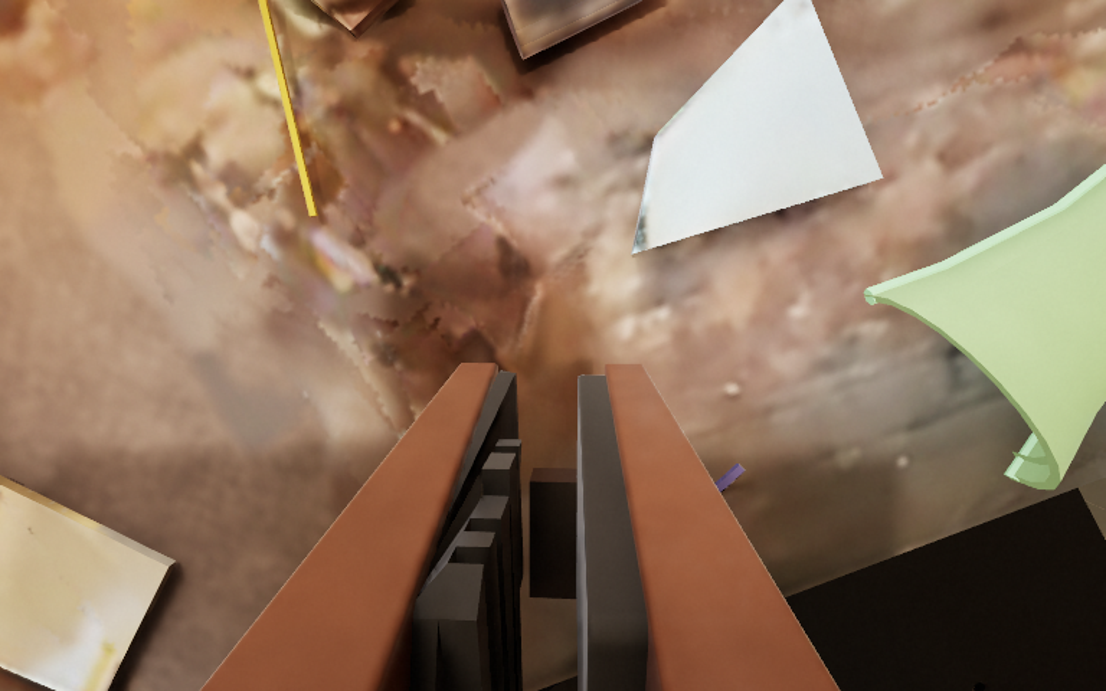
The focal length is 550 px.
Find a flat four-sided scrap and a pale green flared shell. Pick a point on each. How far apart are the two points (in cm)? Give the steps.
Flat four-sided scrap: at (719, 157), depth ~ 8.8 cm
Pale green flared shell: at (1057, 367), depth ~ 7.9 cm
Gap across the image ~ 5.7 cm
Depth gap = 8.8 - 7.9 = 0.9 cm
Straight-line distance = sqrt(gap across the image**2 + depth gap**2) = sqrt(5.7**2 + 0.9**2) = 5.8 cm
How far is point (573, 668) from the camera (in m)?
0.104
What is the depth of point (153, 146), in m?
0.094
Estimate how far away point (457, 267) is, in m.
0.095
